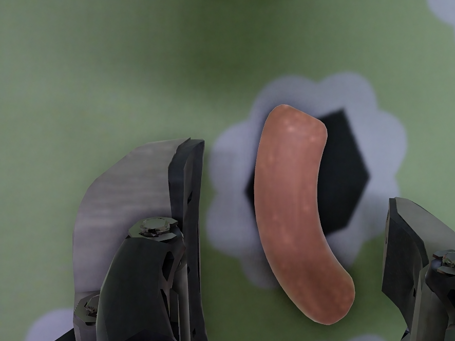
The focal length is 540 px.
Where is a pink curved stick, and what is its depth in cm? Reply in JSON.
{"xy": [304, 264], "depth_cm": 15.8}
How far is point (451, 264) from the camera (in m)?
0.094
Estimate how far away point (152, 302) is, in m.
0.073
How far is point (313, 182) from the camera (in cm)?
15.5
